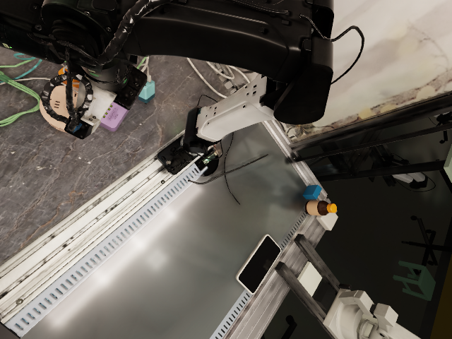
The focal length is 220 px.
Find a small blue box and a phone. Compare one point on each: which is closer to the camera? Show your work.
Small blue box: at (309, 193), depth: about 75.6 cm
Phone: at (249, 281), depth: about 62.6 cm
Comparison: 62.6 < 75.6
Closer to the camera: phone
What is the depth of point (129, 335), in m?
0.49
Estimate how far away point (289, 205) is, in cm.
74.8
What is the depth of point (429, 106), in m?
0.43
